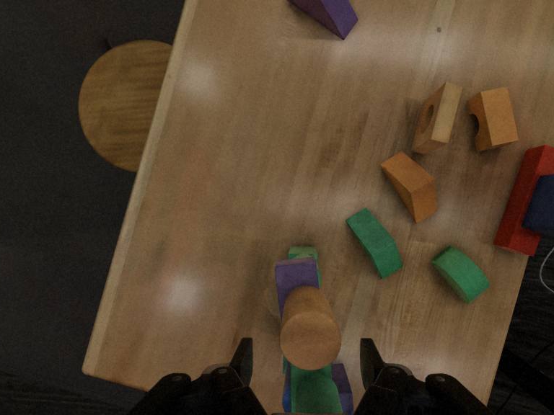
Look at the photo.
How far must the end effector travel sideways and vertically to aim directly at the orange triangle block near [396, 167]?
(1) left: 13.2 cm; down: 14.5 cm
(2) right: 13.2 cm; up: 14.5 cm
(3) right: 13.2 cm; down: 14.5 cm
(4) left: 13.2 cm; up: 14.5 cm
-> 2
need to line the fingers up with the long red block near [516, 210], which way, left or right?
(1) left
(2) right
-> 2
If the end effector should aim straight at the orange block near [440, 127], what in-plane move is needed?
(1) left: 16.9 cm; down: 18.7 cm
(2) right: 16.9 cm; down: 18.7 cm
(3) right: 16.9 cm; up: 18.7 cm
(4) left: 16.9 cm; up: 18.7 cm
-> 3
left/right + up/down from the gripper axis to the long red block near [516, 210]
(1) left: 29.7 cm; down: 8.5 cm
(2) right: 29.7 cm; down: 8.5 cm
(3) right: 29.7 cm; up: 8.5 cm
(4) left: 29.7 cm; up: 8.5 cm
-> 3
